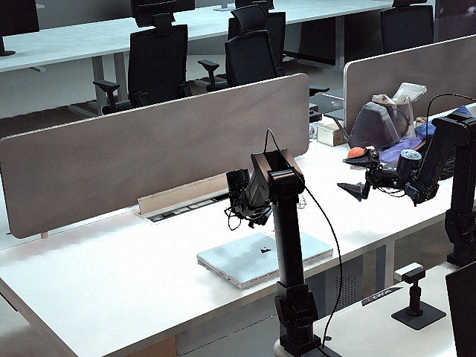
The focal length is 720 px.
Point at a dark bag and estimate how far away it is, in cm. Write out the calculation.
Location: (381, 126)
Edge pixels: (345, 137), (391, 119)
Size in the image = sqrt((391 - 345)^2 + (137 - 119)^2) = 49 px
True size: about 19.3 cm
Depth = focal length * true size / size in the image = 720 * 19.3 / 49 = 283.6 cm
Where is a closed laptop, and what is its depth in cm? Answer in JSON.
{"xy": [252, 255], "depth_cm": 202.9}
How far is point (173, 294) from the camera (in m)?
1.891
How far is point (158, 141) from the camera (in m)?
2.410
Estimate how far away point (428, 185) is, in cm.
199.4
